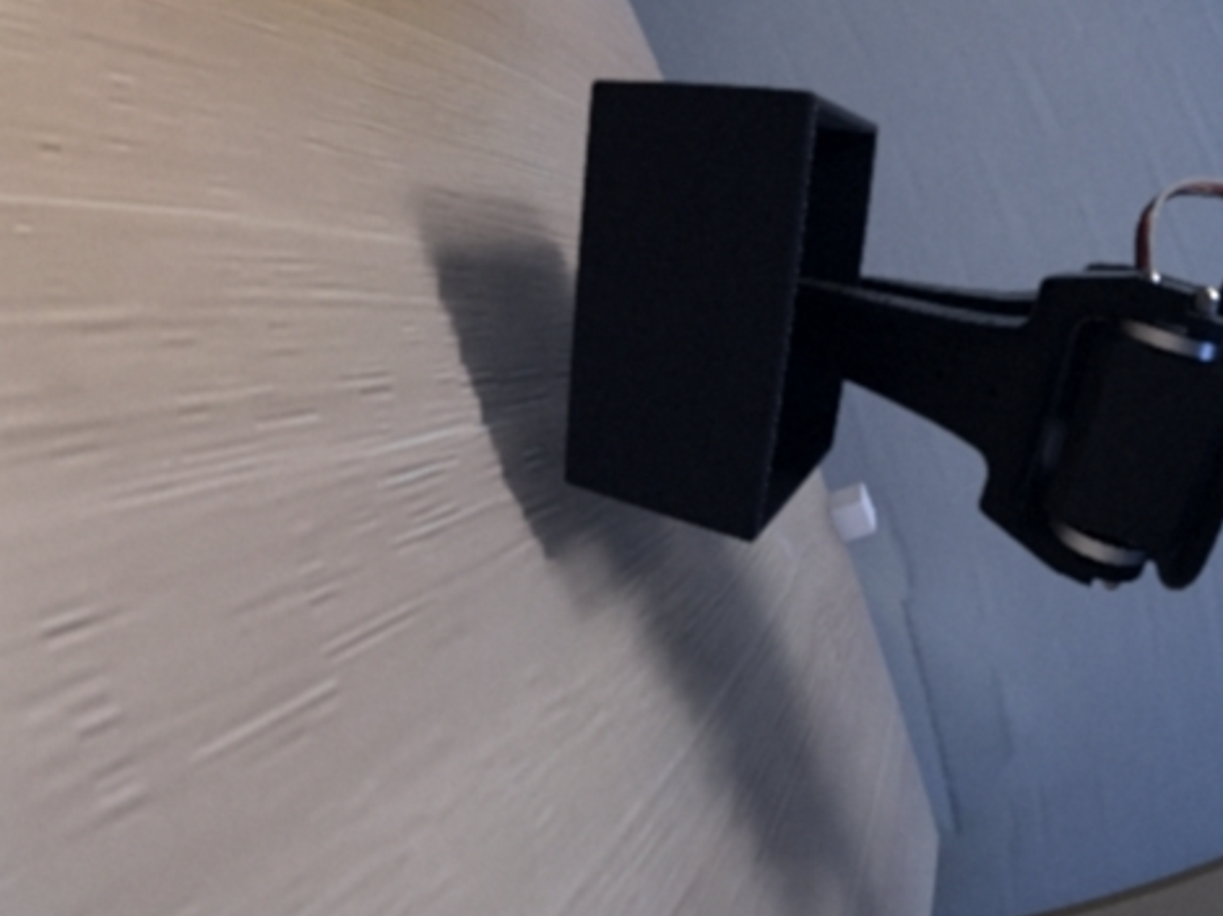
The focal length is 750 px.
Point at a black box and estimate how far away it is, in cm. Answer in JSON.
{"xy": [763, 201], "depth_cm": 10.5}
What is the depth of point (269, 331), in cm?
10.3
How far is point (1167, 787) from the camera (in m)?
0.346
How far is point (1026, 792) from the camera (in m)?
0.385
